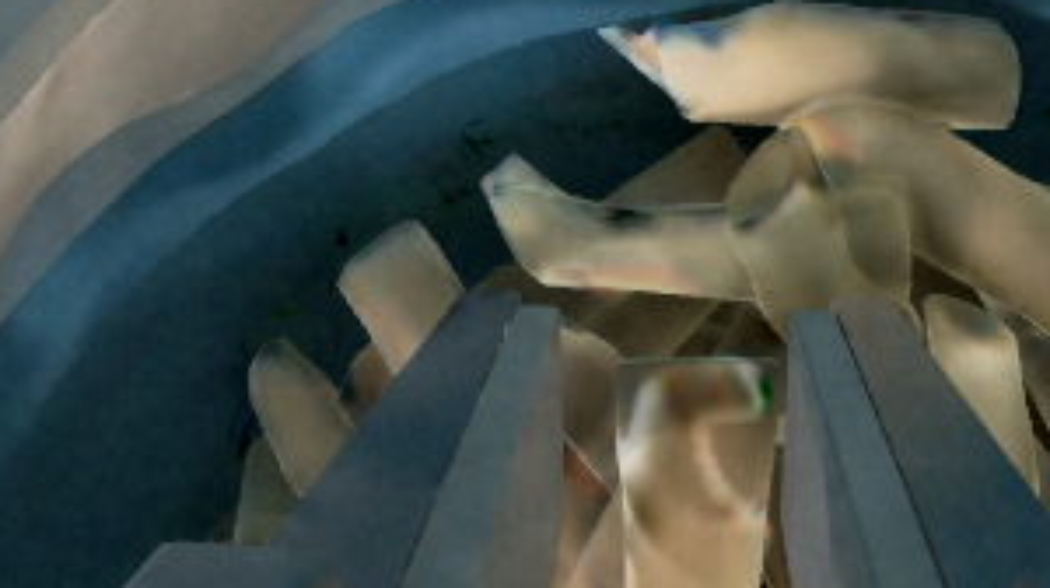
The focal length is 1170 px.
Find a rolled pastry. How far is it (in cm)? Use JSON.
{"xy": [677, 404], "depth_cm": 8.7}
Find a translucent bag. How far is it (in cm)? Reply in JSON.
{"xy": [40, 5], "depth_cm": 10.1}
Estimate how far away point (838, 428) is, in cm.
6.4
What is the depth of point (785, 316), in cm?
11.9
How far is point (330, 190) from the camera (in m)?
0.13
